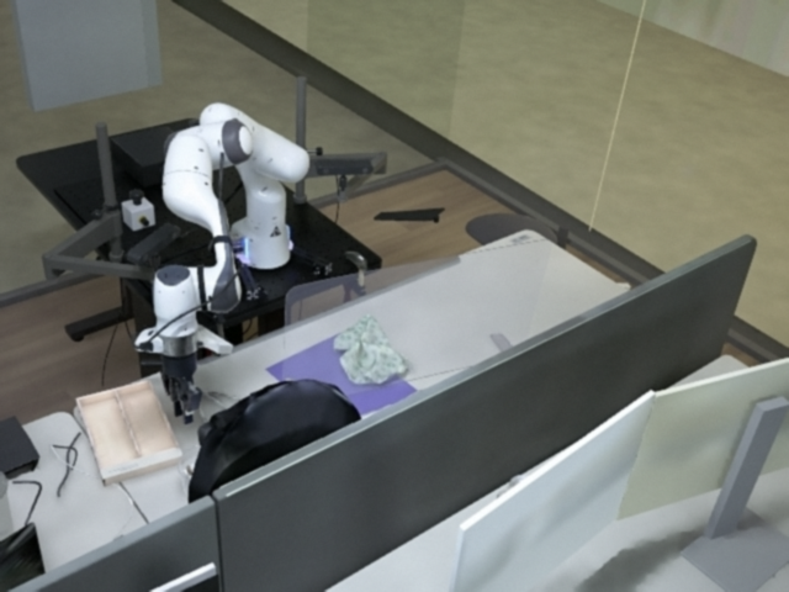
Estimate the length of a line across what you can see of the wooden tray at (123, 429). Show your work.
Real size: about 18.4 cm
Edges: (90, 444), (167, 418)
Size in pixels = sqrt((167 - 90)^2 + (444 - 418)^2) = 81 px
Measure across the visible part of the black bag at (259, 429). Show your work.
Real size: about 29.6 cm
Edges: (194, 464), (339, 388)
Size in pixels = sqrt((339 - 194)^2 + (464 - 388)^2) = 164 px
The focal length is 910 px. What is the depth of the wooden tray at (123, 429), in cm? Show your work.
Distance from the camera = focal length * real size / size in pixels = 910 * 18.4 / 81 = 206.7 cm
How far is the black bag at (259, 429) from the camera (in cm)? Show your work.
Distance from the camera = focal length * real size / size in pixels = 910 * 29.6 / 164 = 164.2 cm
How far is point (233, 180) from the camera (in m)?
3.100
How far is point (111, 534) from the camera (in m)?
1.930
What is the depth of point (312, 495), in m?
1.674
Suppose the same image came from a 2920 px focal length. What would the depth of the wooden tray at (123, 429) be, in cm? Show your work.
Distance from the camera = focal length * real size / size in pixels = 2920 * 18.4 / 81 = 663.3 cm
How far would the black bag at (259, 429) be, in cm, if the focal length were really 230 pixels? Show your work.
Distance from the camera = focal length * real size / size in pixels = 230 * 29.6 / 164 = 41.5 cm
